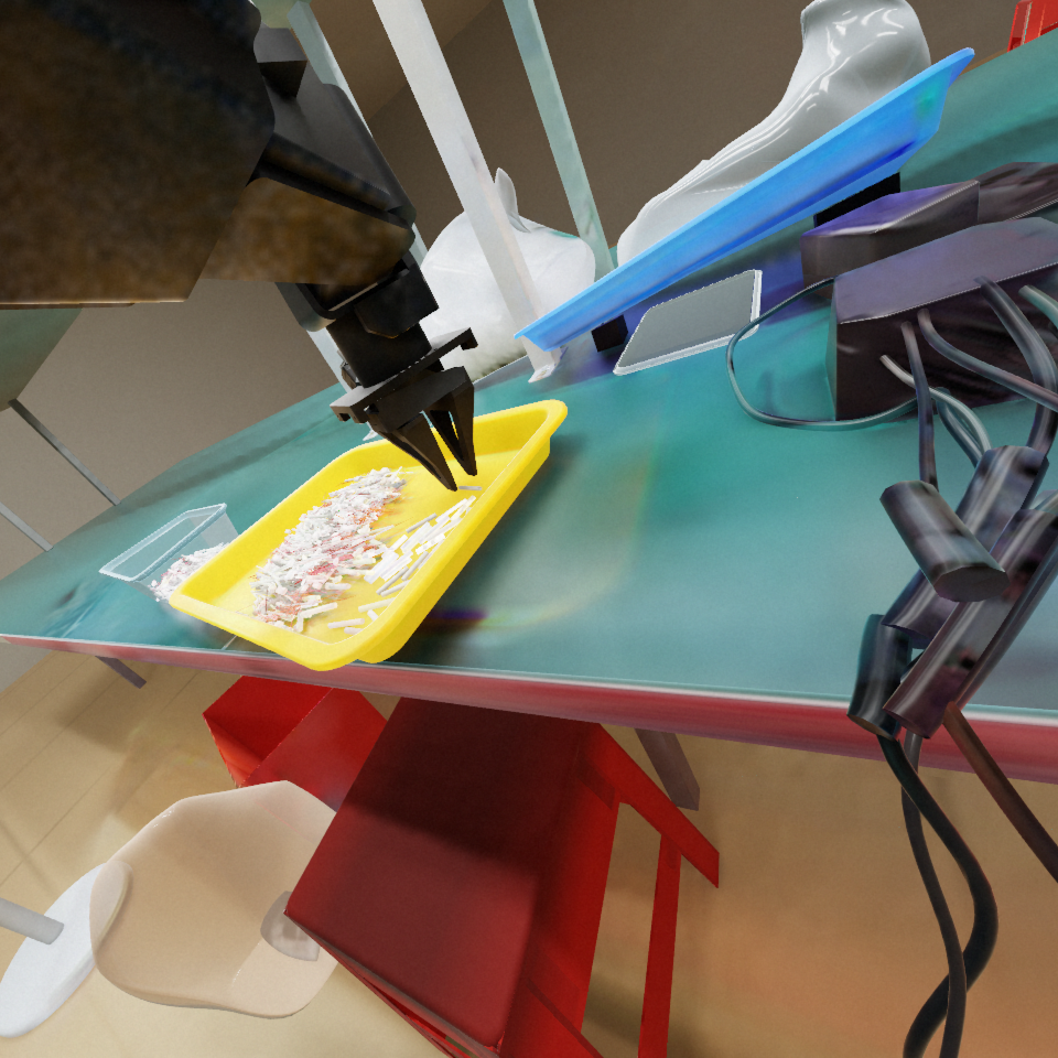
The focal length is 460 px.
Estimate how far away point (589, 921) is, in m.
0.43
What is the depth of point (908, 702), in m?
0.11
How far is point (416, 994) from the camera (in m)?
0.37
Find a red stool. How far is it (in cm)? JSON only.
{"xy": [442, 866], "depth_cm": 43.3}
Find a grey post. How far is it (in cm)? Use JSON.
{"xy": [418, 39], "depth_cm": 40.1}
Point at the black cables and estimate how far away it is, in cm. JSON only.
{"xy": [975, 617], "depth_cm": 11.3}
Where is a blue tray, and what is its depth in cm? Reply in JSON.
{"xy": [723, 228], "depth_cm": 34.1}
